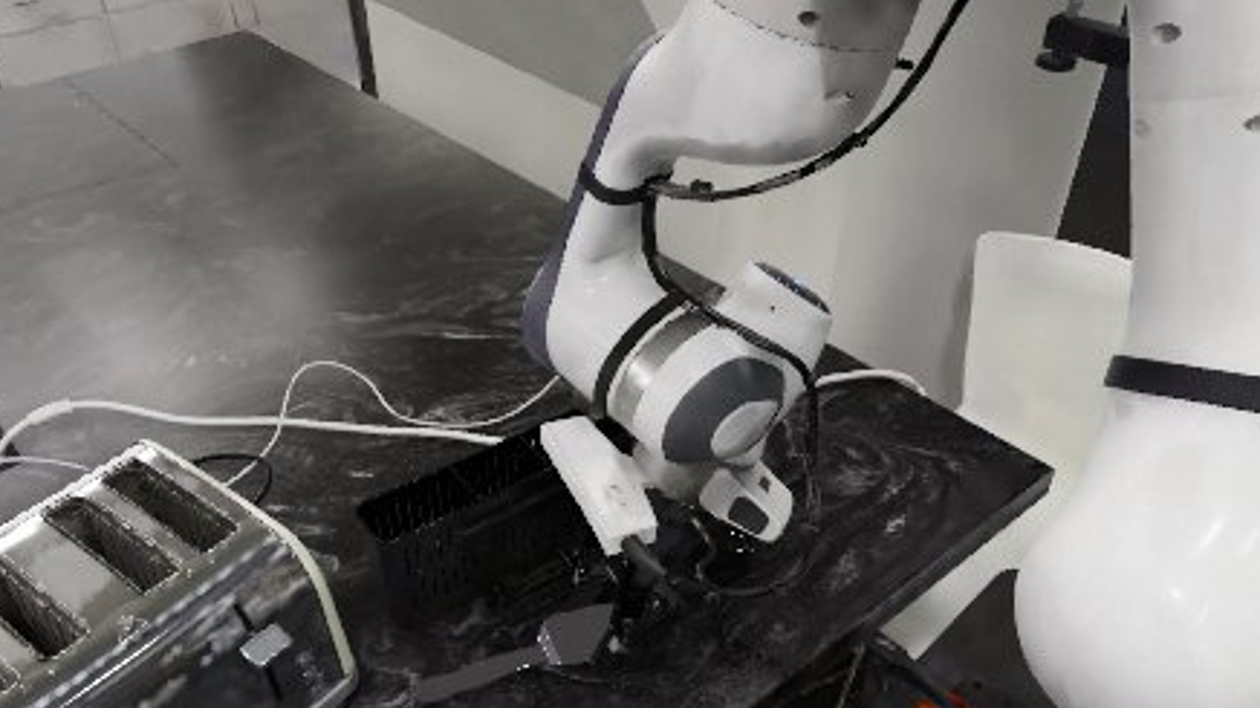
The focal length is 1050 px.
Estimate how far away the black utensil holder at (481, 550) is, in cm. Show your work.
Real size ≈ 13.7 cm
Edges: (459, 459), (519, 597)
Size in pixels = √((519 - 459)² + (597 - 459)²) = 150 px
Depth = focal length × real size / size in pixels = 1050 × 13.7 / 150 = 95.9 cm
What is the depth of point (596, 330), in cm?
68.5
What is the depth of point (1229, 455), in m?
0.371
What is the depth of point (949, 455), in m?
1.095
